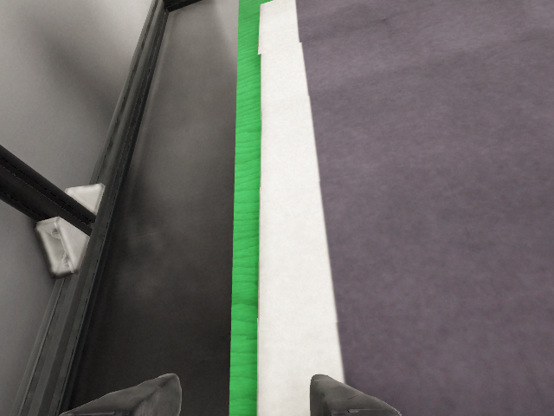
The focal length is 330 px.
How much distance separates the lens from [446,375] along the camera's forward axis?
0.306 ft

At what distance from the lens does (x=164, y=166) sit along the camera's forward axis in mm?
306

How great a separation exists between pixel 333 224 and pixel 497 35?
0.135m

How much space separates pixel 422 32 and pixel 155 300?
0.773 ft

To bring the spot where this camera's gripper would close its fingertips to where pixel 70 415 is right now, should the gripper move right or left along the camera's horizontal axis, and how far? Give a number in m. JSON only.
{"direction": "left", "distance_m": 0.028}

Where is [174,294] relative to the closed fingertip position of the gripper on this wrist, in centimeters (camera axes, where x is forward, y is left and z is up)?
(13.7, 6.2, -1.2)

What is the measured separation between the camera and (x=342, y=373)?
0.331 feet

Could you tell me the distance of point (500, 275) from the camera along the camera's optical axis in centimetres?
10.4

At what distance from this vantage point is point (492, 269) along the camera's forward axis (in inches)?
4.15

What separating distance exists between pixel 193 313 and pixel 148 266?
58 mm

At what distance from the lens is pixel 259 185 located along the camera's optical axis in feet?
0.529

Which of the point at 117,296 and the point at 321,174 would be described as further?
the point at 117,296

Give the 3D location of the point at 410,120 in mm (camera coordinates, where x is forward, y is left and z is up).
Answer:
(152, -62, 40)

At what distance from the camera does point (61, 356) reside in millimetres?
203

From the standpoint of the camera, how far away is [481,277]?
105 millimetres

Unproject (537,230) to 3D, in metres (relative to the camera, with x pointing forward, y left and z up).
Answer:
(0.109, -0.086, -0.007)

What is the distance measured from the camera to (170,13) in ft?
1.718

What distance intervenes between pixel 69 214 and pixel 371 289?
220 millimetres

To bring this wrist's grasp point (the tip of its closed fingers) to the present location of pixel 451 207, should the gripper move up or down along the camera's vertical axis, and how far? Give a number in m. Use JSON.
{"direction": "up", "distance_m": 0.047}

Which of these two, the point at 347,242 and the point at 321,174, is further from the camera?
the point at 321,174

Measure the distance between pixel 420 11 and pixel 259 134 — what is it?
12.4 cm

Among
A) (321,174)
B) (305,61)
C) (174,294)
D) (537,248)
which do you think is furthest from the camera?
(174,294)

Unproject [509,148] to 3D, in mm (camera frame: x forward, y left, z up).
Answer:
(129, -91, 23)

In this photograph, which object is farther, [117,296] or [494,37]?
[117,296]

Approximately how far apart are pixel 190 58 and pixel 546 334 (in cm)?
43.5

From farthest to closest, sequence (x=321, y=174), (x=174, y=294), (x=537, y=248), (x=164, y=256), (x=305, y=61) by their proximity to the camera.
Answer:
(x=164, y=256)
(x=174, y=294)
(x=305, y=61)
(x=321, y=174)
(x=537, y=248)

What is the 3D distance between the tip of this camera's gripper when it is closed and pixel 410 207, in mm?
85
